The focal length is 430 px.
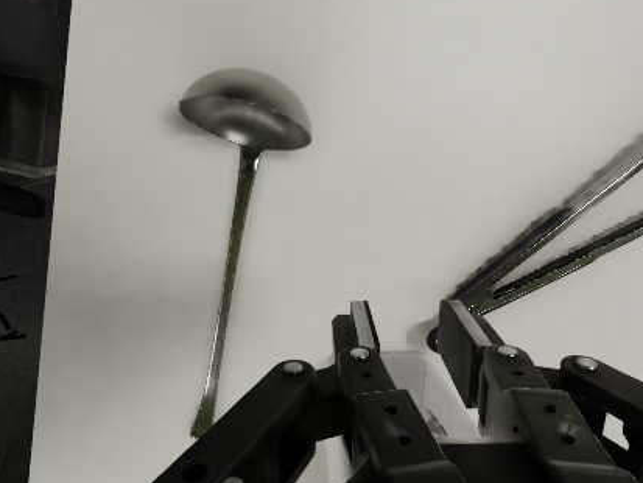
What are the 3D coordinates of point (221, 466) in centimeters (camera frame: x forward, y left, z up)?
(8.2, 1.9, -4.3)

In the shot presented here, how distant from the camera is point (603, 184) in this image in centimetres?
35.1

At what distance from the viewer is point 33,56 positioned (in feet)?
1.920

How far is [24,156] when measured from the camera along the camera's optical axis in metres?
0.853

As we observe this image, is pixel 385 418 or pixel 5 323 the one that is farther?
pixel 5 323

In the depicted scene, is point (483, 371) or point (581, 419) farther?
point (483, 371)

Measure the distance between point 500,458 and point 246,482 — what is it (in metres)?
0.051

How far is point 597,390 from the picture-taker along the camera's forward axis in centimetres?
10.5

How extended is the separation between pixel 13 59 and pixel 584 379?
0.680 meters

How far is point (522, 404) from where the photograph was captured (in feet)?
0.299

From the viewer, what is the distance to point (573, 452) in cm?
7.8

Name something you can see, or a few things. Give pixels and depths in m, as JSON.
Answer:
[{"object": "silver metal ladle", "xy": [229, 109], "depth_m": 0.326}]

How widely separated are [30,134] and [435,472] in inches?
39.36

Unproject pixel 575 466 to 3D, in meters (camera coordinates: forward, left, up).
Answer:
(0.072, -0.042, -0.038)

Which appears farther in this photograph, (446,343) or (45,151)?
(45,151)

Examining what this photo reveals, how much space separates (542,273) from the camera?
1.255 feet

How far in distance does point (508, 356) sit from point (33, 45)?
2.289ft

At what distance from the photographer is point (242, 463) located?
84mm
